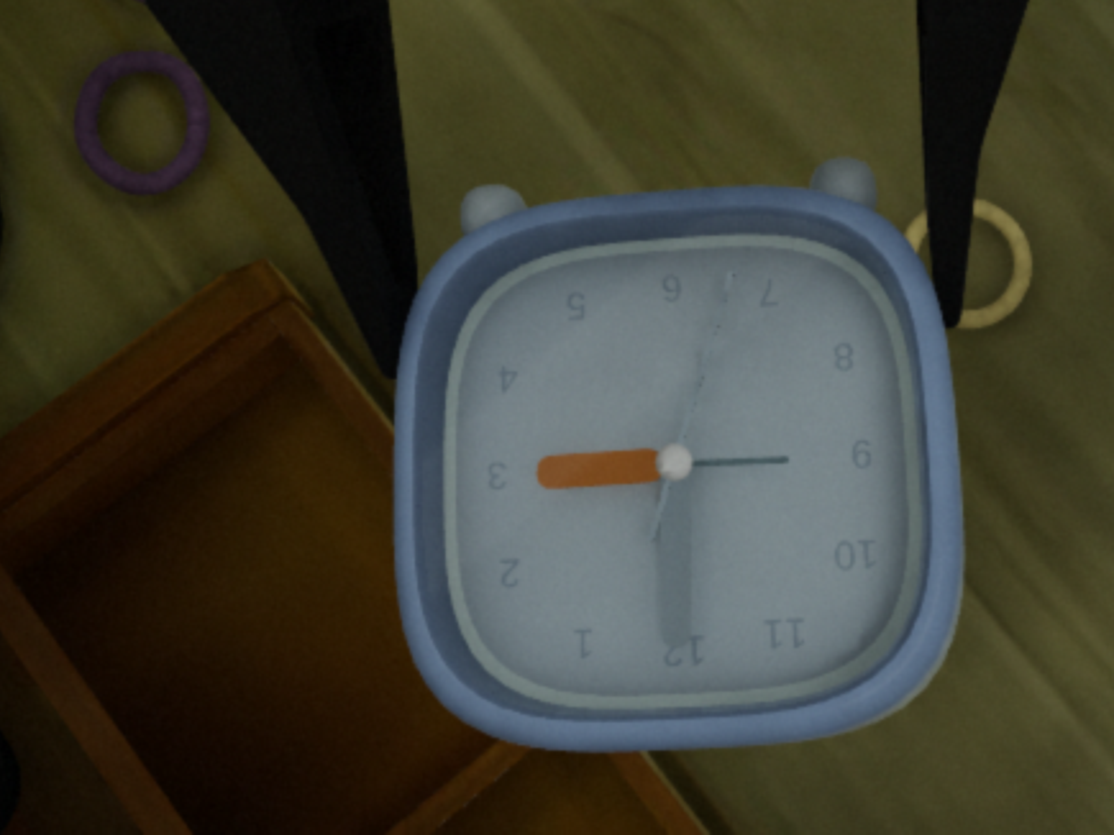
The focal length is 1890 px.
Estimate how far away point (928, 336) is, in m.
0.298
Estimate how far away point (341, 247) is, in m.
0.299
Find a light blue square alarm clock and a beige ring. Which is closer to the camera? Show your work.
Light blue square alarm clock: pixel (592, 405), depth ≈ 30.4 cm
Beige ring: pixel (1017, 252), depth ≈ 57.0 cm
Depths: 30.4 < 57.0
Closer: light blue square alarm clock
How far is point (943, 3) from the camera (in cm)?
27.7
